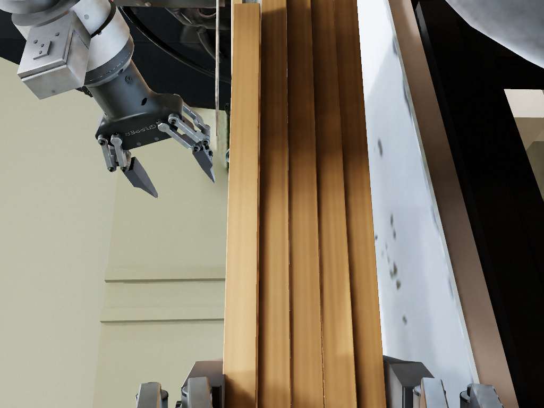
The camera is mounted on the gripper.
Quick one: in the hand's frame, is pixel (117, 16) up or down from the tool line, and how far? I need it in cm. Up 21.5cm
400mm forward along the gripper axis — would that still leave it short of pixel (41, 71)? No
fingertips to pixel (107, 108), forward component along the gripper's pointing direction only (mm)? 264mm
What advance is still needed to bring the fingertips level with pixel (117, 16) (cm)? 21.9cm
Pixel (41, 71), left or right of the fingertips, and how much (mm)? Left 184mm
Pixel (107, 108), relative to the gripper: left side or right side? Left
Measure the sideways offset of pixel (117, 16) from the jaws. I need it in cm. Left 14.9cm
